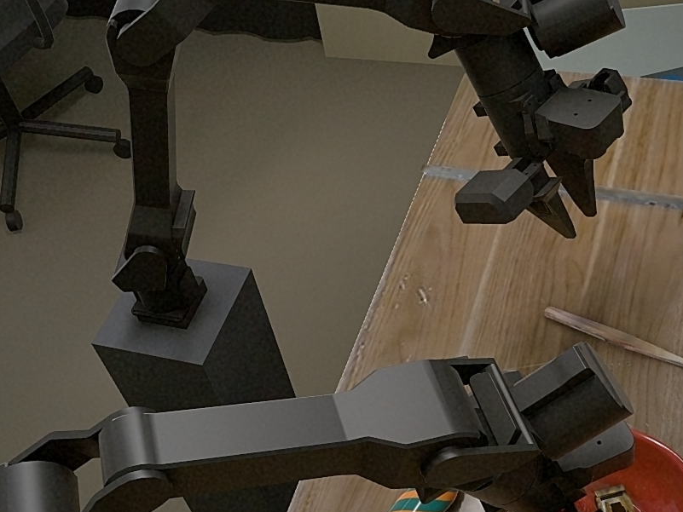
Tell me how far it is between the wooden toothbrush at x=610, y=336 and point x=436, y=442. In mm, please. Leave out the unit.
426

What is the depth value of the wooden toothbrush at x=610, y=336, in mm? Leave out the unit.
916

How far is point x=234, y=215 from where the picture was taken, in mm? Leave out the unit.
2409

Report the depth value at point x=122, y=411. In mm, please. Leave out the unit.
533

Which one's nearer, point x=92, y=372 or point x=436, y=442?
point x=436, y=442

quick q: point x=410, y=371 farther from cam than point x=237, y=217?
Nope.

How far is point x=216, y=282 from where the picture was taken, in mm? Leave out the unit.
1063

